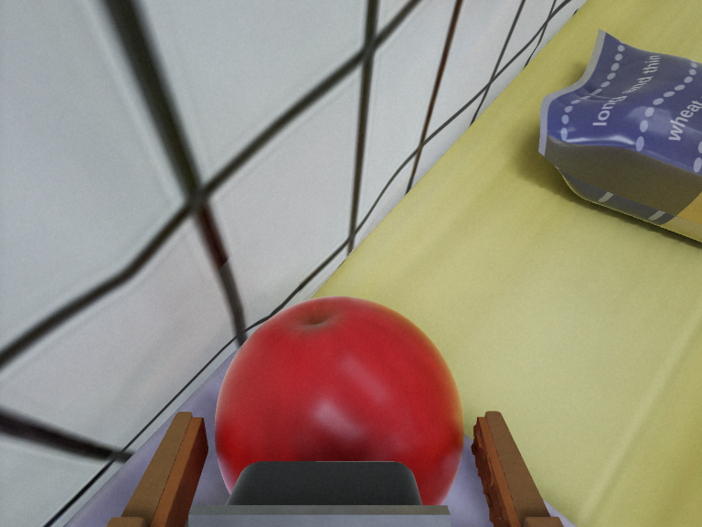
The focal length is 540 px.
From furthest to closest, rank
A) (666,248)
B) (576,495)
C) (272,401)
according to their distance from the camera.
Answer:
(666,248), (576,495), (272,401)

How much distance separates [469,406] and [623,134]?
0.384 ft

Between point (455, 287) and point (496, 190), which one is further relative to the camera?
point (496, 190)

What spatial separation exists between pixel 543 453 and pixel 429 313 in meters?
0.07

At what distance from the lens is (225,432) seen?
5.25 inches

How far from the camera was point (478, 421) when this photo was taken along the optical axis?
0.14 meters

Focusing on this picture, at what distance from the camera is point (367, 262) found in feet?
0.72

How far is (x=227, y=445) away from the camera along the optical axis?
13.2 cm

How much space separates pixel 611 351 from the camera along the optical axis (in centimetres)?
21.2

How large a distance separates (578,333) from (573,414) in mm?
33

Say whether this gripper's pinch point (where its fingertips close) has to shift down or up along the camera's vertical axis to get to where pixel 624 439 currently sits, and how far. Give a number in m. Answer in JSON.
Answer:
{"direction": "down", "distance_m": 0.019}

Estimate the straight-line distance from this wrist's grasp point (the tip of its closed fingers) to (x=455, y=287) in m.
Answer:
0.09

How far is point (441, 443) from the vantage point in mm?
130

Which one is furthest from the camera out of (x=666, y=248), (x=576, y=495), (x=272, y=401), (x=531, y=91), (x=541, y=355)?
(x=531, y=91)

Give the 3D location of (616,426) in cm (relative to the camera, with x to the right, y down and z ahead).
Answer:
(9.9, 6.1, 20.0)

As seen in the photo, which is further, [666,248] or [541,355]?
[666,248]

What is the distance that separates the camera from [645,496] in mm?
190

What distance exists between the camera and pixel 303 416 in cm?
12.1

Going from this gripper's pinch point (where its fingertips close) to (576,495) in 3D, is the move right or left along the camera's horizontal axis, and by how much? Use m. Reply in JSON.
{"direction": "right", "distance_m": 0.082}

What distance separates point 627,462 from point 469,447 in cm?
6.4

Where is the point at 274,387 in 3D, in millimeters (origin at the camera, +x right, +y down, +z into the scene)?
(-18, 29, 126)

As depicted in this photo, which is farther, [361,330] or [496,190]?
[496,190]

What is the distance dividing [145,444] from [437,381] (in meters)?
0.10

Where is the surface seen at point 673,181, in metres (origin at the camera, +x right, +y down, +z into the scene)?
(0.123, -0.031, 0.205)

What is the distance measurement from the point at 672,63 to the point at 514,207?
0.08m

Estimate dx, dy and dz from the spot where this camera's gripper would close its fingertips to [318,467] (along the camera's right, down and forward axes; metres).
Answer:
(-0.001, -0.019, -0.075)

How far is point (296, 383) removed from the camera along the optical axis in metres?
0.12
